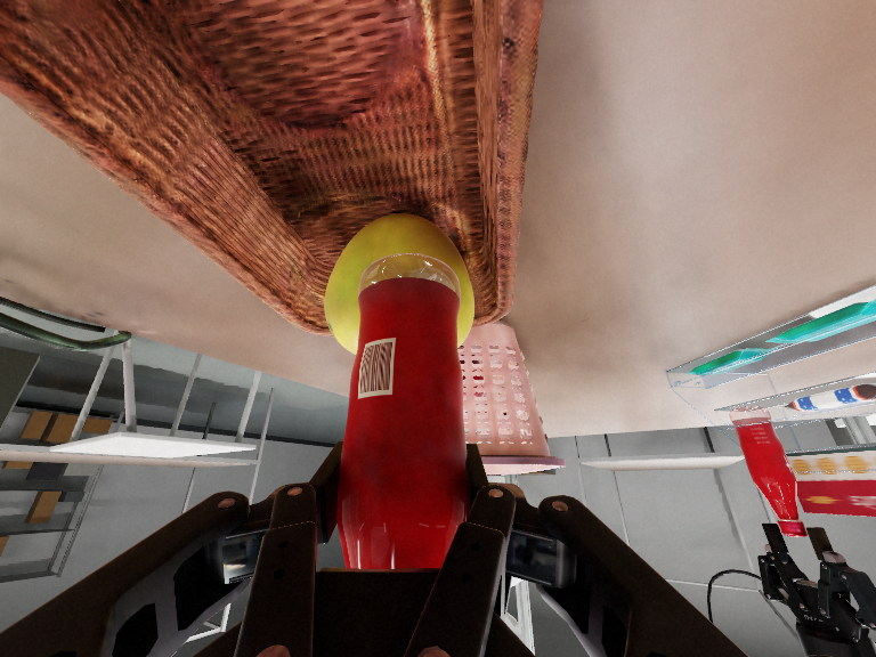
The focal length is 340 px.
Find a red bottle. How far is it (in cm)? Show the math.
Position in the image: (418, 307)
Edges: (348, 411), (462, 411)
Apparent size = 462 - 348 = 114 px
True size ≈ 4.7 cm
Distance = focal length × true size / apparent size = 340 × 4.7 / 114 = 14.0 cm
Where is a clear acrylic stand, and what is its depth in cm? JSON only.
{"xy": [730, 407], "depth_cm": 57.0}
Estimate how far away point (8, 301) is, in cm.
36.6
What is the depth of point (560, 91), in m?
0.185
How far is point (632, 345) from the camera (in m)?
0.516
